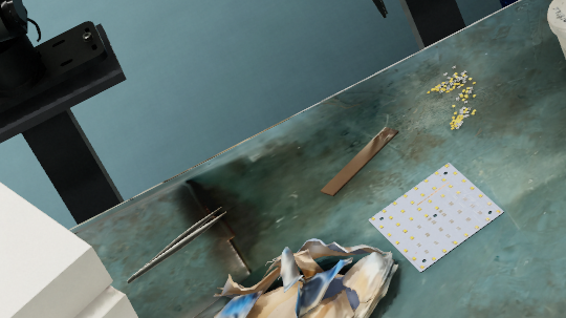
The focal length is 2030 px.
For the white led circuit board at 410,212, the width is 0.10 meters.
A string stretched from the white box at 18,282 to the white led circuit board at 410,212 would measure 0.40 meters.
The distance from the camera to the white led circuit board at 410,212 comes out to 2.00 meters.
